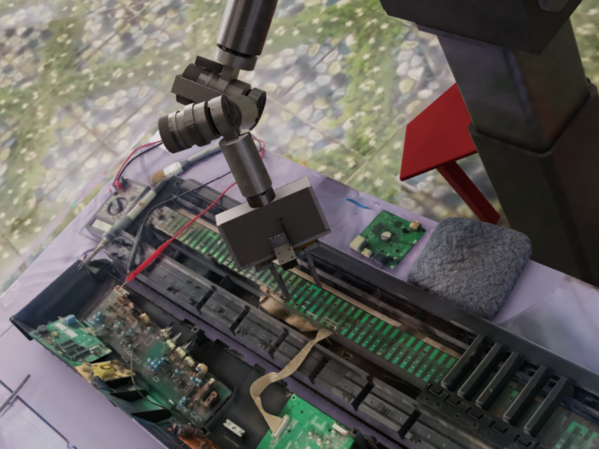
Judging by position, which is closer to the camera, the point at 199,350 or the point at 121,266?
the point at 199,350

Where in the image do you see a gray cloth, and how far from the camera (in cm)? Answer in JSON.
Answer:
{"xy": [466, 278], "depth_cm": 144.9}

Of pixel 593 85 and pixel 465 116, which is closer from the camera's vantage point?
pixel 593 85

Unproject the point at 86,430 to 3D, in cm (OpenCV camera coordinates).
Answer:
(-36.5, 35.3, 163.3)

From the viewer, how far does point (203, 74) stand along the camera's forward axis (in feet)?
5.408

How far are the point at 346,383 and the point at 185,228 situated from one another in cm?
47.6

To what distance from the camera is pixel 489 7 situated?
1.243m

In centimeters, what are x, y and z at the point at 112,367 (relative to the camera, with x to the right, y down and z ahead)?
(-31.3, 24.0, 159.5)

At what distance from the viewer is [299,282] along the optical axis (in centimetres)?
155.2

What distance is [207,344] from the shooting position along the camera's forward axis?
1588 mm

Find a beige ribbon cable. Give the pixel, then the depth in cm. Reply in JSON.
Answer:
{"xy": [291, 368], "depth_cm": 144.0}

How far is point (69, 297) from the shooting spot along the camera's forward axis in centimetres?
177.4

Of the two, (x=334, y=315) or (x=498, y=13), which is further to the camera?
(x=334, y=315)

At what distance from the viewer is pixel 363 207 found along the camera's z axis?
1.667 m

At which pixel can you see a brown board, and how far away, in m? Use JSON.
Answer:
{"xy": [188, 431], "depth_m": 1.451}

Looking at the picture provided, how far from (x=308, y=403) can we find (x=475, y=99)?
1.750ft

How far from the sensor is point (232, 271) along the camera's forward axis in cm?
162.6

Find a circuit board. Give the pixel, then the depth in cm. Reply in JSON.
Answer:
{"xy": [160, 352], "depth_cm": 161.8}

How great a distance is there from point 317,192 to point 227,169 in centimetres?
22.7

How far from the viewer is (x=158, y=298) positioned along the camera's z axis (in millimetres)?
1743

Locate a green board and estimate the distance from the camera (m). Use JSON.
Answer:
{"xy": [60, 337], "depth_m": 1.683}

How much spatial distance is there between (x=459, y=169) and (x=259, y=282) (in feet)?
2.580
